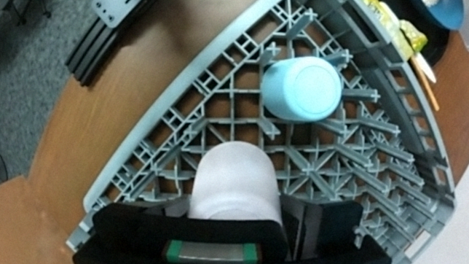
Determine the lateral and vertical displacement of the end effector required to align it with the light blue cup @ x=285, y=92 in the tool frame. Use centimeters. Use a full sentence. The gripper is lined up with the light blue cup @ x=285, y=92 once it moves 4.3 cm to the right and 7.9 cm up.
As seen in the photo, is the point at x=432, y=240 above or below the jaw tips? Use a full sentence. In the photo, the point at x=432, y=240 is below the jaw tips.
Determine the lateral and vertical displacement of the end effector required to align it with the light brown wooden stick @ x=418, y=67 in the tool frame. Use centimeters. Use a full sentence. The gripper is lined up with the light brown wooden stick once it moves 29.9 cm to the right and 13.5 cm up.
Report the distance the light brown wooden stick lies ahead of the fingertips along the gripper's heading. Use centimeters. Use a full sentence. In the gripper's forward direction, the gap from the tips to the light brown wooden stick measures 11.4 cm.
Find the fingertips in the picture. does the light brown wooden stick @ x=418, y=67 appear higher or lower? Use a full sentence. In the picture, the light brown wooden stick @ x=418, y=67 appears higher than the fingertips.
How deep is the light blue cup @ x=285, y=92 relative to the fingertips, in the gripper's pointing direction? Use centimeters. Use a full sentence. In the gripper's forward direction, the gap from the tips to the light blue cup @ x=285, y=92 measures 3.8 cm.
